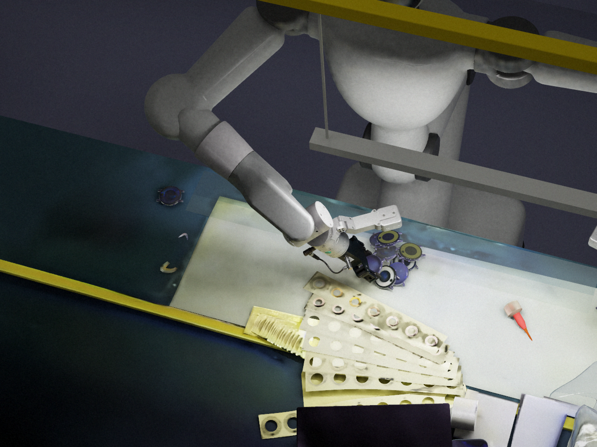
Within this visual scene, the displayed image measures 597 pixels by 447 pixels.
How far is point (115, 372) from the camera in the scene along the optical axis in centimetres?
303.9

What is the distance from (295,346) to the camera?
3031 millimetres

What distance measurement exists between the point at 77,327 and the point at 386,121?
2.517ft

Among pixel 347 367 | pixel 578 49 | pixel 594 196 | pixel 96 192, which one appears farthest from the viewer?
pixel 96 192

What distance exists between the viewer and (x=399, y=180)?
10.396 feet

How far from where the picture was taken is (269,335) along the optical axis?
3.049 meters

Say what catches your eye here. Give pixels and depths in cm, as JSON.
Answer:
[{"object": "small white cylinder", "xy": [461, 411], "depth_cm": 286.6}]

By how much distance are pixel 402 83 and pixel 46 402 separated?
95.2 centimetres

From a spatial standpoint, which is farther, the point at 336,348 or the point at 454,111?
the point at 454,111

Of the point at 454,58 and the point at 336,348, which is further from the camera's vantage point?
the point at 336,348

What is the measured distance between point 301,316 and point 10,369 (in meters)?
0.600

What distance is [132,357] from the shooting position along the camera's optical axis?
3056 mm

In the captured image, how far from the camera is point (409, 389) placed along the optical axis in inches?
116.50

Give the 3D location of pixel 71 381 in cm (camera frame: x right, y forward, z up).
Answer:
(-45.8, 303.3, -31.9)

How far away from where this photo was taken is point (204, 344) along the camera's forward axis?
3.064 m

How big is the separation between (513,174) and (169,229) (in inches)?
35.55

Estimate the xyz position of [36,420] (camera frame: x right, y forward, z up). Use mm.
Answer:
(-519, 2987, -391)

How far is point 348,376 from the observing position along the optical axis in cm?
298.3
